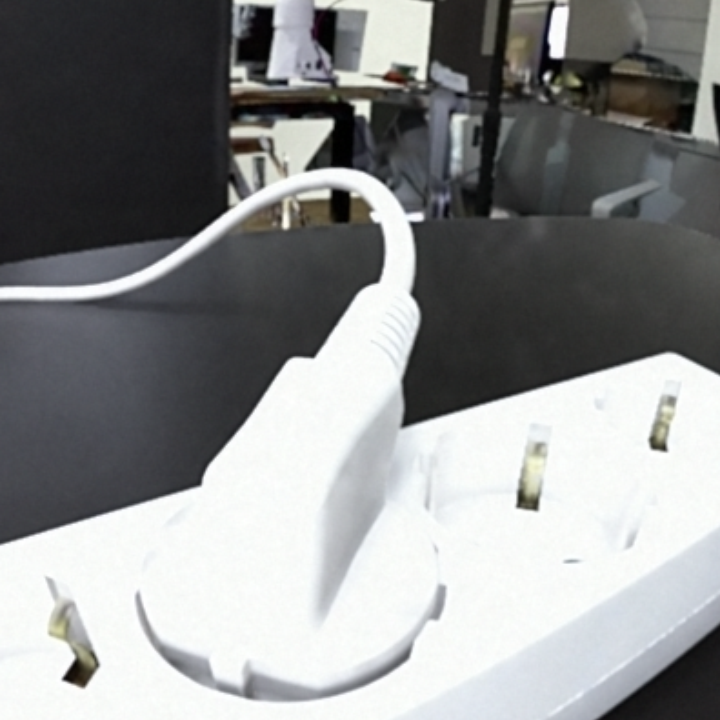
Depth to the kettle power cable at [390, 211], please. Give it in centimetres.
15.1 cm.
How far into the scene is the spot at pixel [710, 586], counting from the camera (centimetres)?
9.4 cm.
What distance is the spot at pixel [237, 697] from the camera at (centimetres)?
6.0 cm.
What's the depth to the spot at pixel [610, 690] (centimetres)?
8.8 cm.
